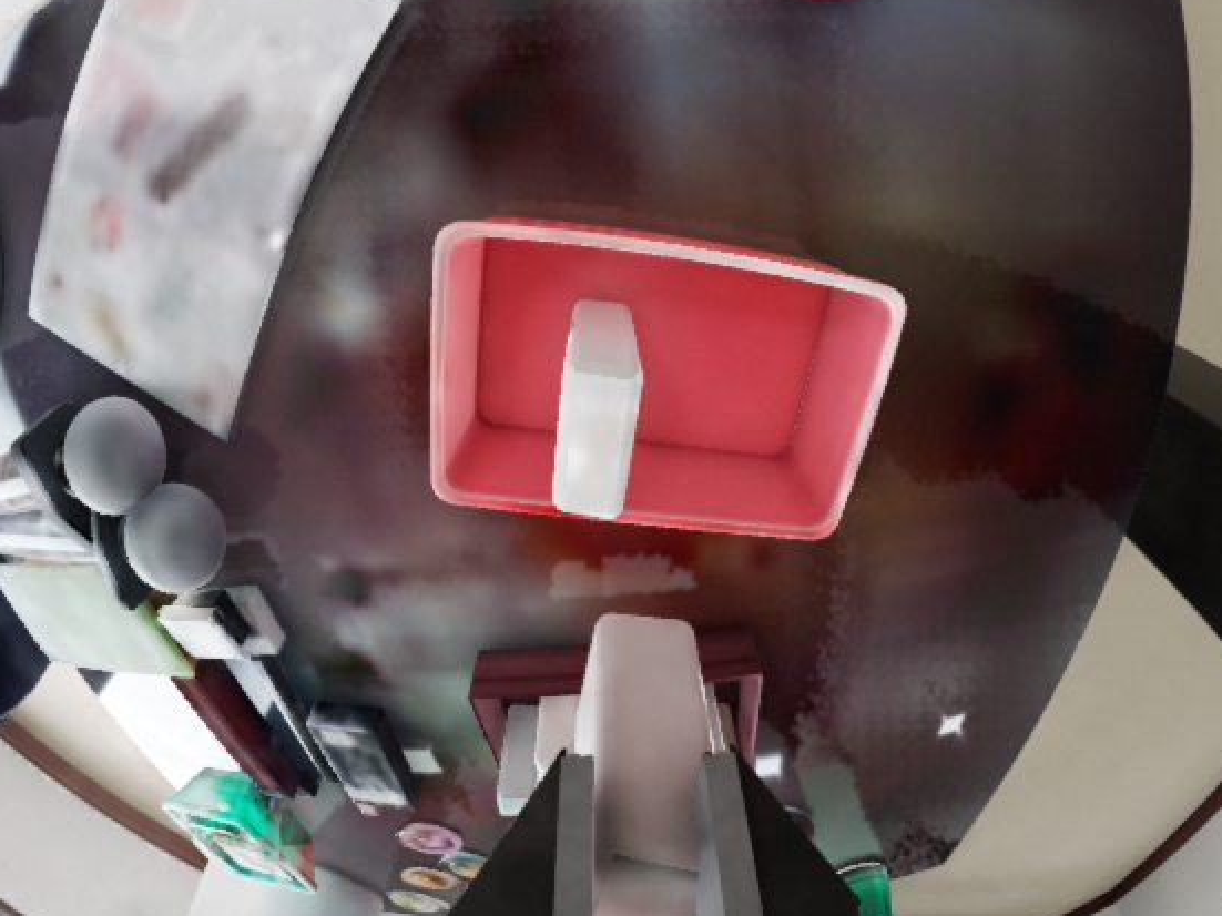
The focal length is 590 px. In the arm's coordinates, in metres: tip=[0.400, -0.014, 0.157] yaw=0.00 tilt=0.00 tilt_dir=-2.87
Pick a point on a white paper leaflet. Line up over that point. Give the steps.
White paper leaflet: pixel (191, 23)
Going straight down, the gripper lands at: (622, 435)
Error right in the image ≈ -0.177 m
Error up in the image ≈ 0.194 m
Image right, in the arm's axes = (cos(yaw), sin(yaw)) = (cos(0.00), sin(0.00)) = (1.000, 0.000)
Image up, in the arm's axes = (-sin(yaw), cos(yaw)) = (0.000, 1.000)
Move = error right × image right + error up × image up = -0.177 × (1.000, 0.000) + 0.194 × (0.000, 1.000) = (-0.177, 0.194) m
Goal = tip + move = (0.400, -0.014) + (-0.177, 0.194) = (0.223, 0.180) m
Length of the move = √((-0.177)² + 0.194²) = 0.263 m
Already lined up (within 0.02 m)? 0.263 ≥ 0.02, so no
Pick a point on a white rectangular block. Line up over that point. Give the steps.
White rectangular block: pixel (602, 466)
Going straight down, the gripper lands at: (622, 435)
Error right in the image ≈ -0.009 m
Error up in the image ≈ 0.027 m, ignoring height (the point only appears below the landing spot because of the viewpoint)
Image right, in the arm's axes = (cos(yaw), sin(yaw)) = (cos(0.00), sin(0.00)) = (1.000, 0.000)
Image up, in the arm's axes = (-sin(yaw), cos(yaw)) = (0.000, 1.000)
Move = error right × image right + error up × image up = -0.009 × (1.000, 0.000) + 0.027 × (0.000, 1.000) = (-0.009, 0.027) m
Goal = tip + move = (0.400, -0.014) + (-0.009, 0.027) = (0.391, 0.013) m
Length of the move = √((-0.009)² + 0.027²) = 0.028 m
Already lined up (within 0.02 m)? 0.028 ≥ 0.02, so no
